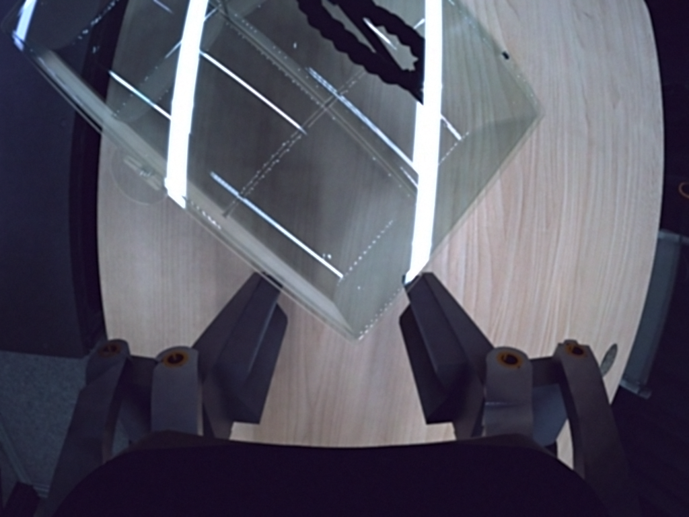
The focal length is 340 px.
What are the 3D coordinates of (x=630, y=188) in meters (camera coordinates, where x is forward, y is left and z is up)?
(0.278, -0.324, 0.080)

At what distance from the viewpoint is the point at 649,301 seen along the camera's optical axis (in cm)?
115.6

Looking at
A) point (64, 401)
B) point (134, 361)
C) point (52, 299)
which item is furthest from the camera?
point (64, 401)

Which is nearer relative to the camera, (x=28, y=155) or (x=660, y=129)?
(x=28, y=155)

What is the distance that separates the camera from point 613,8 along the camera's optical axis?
230 mm

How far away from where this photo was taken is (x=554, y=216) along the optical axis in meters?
0.23

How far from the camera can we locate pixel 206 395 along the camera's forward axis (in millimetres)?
66

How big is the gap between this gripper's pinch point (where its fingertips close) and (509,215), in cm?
15.2

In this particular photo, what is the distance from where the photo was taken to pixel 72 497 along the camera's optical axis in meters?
0.009

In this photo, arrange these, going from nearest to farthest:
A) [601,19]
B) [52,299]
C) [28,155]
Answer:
1. [601,19]
2. [28,155]
3. [52,299]

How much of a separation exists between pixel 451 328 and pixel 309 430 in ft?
0.51

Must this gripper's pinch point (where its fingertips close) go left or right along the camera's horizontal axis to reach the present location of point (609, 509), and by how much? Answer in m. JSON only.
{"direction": "right", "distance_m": 0.038}

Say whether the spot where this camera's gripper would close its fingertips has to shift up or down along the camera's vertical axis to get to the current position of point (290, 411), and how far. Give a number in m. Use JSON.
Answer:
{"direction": "down", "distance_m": 0.079}

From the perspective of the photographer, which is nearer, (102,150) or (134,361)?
(134,361)

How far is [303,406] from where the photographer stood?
19.4cm

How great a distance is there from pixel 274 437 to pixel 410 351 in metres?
0.14

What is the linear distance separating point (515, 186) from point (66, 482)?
0.853 ft

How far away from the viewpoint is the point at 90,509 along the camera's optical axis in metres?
0.01

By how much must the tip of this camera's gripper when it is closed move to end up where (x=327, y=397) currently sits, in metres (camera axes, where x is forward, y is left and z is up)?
(0.068, 0.010, -0.071)

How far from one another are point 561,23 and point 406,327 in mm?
303

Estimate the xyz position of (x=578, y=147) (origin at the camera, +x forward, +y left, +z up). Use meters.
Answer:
(0.233, -0.204, 0.097)

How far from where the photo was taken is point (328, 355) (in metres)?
0.19

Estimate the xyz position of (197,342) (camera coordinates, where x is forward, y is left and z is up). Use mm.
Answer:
(80, 38, -22)

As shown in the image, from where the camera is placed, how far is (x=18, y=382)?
0.61 metres

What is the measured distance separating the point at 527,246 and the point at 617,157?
0.18m

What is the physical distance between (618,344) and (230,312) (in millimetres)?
479

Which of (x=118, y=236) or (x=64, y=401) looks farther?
(x=64, y=401)
